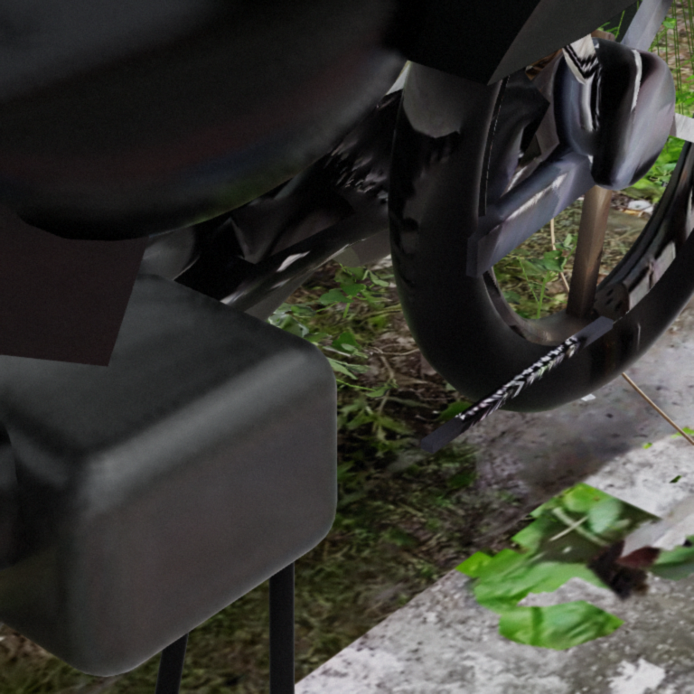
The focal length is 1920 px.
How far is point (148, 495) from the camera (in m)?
1.243
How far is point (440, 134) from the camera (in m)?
1.528
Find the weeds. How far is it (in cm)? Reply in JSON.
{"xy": [328, 298], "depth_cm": 216.6}
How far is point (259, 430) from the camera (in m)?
1.312
